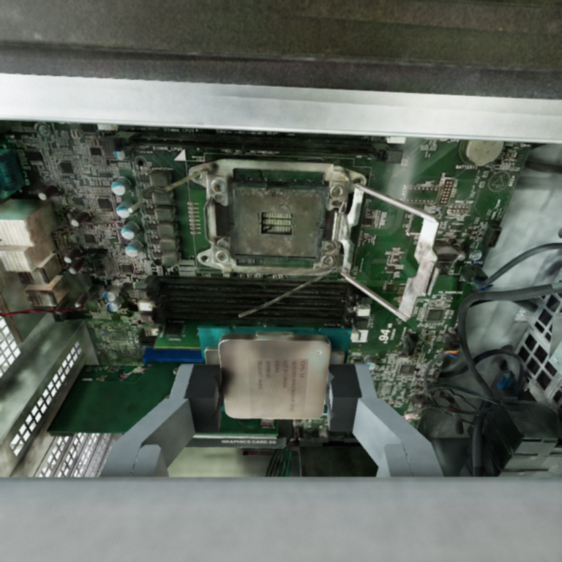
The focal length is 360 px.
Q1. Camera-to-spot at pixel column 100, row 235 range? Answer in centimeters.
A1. 23.3 cm, roughly.

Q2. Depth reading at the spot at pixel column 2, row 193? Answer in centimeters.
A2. It's 20.5 cm away.

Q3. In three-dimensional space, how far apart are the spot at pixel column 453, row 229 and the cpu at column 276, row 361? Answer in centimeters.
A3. Somewhere around 16.9 cm.

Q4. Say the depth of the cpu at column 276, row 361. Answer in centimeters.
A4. Roughly 12.7 cm from the viewpoint.

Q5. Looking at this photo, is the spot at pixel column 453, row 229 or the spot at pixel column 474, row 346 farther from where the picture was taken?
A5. The spot at pixel column 474, row 346 is further away.

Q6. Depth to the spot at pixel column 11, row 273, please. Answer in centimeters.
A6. The camera is 22.2 cm from the spot at pixel column 11, row 273.

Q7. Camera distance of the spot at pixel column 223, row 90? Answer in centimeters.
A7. About 5.5 cm.

